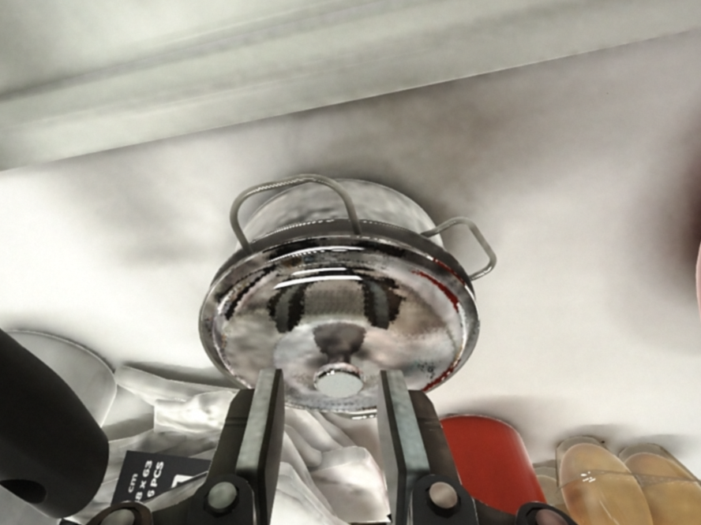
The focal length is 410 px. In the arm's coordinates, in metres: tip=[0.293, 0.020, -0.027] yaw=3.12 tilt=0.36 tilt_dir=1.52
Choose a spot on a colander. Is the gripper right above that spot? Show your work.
Colander: at (233, 208)
Going straight down, the gripper lands at: (329, 380)
Offset right in the image ≈ -0.028 m
Offset up in the image ≈ 0.050 m
Image right, in the arm's axes = (cos(yaw), sin(yaw)) = (cos(3.12), sin(3.12)) = (-1.000, 0.022)
Image up, in the arm's axes = (-sin(yaw), cos(yaw)) = (-0.022, -1.000)
Move = offset right × image right + offset up × image up = -0.028 × (-1.000, 0.022) + 0.050 × (-0.022, -1.000) = (0.027, -0.051) m
Goal = tip + move = (0.293, 0.020) + (0.027, -0.051) = (0.320, -0.031) m
Distance to move = √(0.027² + (-0.051)²) = 0.058 m
Lined up (within 0.02 m)? 0.058 ≥ 0.02, so no
